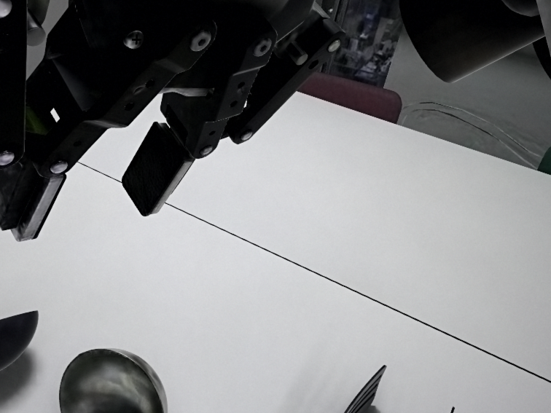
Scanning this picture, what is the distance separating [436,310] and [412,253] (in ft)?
0.41

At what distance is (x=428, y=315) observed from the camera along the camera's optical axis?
2.090 feet

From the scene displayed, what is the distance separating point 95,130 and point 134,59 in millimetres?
26

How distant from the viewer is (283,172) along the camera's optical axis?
91.4 centimetres

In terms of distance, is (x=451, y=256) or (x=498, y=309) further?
(x=451, y=256)

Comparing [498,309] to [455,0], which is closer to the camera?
[455,0]

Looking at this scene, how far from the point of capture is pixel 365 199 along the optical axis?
0.89m

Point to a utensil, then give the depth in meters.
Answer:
(125,410), 0.407 meters

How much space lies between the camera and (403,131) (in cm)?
127.7

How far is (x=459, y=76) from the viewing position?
0.07 meters

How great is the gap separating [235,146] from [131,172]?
761mm

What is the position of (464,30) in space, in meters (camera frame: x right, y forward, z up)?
(0.024, 0.067, 0.022)

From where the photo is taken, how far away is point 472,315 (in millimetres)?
659

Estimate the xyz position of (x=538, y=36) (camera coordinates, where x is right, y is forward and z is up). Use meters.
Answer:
(0.033, 0.068, 0.021)

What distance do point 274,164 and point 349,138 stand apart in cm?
27.4

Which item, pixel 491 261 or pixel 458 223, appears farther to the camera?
pixel 458 223

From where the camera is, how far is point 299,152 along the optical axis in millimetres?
1016

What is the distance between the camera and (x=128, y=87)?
135 mm
